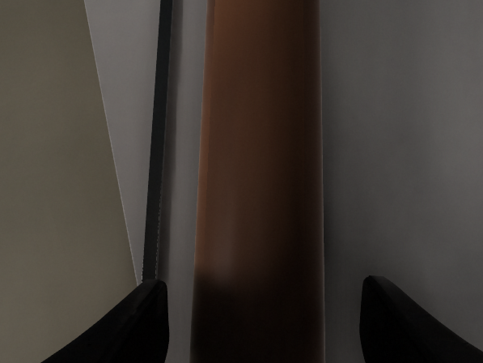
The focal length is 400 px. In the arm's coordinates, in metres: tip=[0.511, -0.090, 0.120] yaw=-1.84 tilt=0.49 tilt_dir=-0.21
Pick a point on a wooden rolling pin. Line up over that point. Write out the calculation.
Wooden rolling pin: at (246, 67)
Where the gripper would land: (268, 294)
Error right in the picture ≈ -0.007 m
Error up in the picture ≈ 0.068 m
Picture right, in the arm's axes = (cos(yaw), sin(yaw)) = (cos(-1.84), sin(-1.84)) = (-0.266, -0.964)
Picture up, in the arm's axes = (-sin(yaw), cos(yaw)) = (0.964, -0.266)
Move = error right × picture right + error up × picture up = -0.007 × (-0.266, -0.964) + 0.068 × (0.964, -0.266) = (0.067, -0.011) m
New position = tip + move = (0.511, -0.090) + (0.067, -0.011) = (0.578, -0.101) m
Length of the move = √(0.067² + (-0.011)²) = 0.068 m
Already lined up (within 0.02 m)? 0.068 ≥ 0.02, so no
